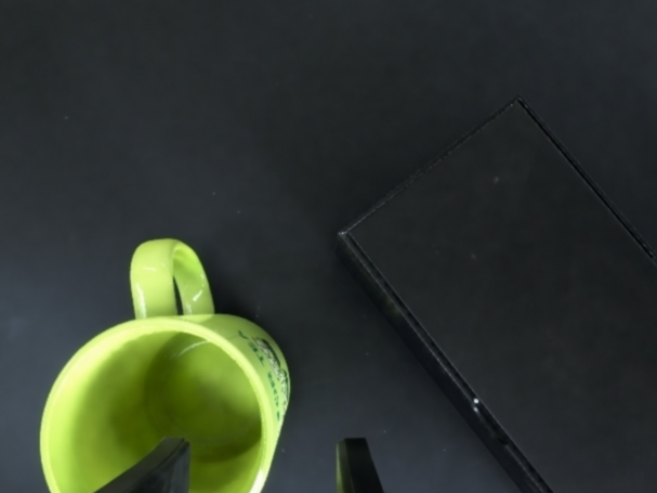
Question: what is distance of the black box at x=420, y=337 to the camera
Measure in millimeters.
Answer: Close to 179 millimeters.

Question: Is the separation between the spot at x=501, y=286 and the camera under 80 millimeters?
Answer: no

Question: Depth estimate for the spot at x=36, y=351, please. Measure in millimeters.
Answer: That's 249 millimeters.

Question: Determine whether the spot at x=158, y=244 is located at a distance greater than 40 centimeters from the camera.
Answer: no

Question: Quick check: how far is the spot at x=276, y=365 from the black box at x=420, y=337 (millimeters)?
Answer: approx 72 millimeters

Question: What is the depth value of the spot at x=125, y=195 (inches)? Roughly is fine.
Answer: 10 inches from the camera.

